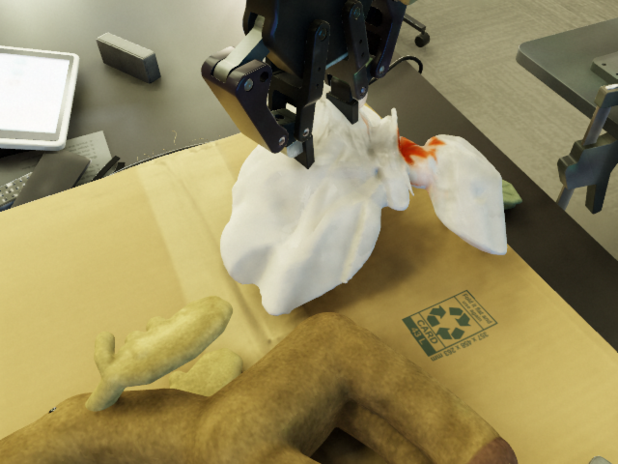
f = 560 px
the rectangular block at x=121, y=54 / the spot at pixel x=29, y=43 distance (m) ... 0.26
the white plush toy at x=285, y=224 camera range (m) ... 0.34
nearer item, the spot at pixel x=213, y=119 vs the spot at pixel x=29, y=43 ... spot at pixel x=213, y=119
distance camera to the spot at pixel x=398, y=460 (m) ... 0.26
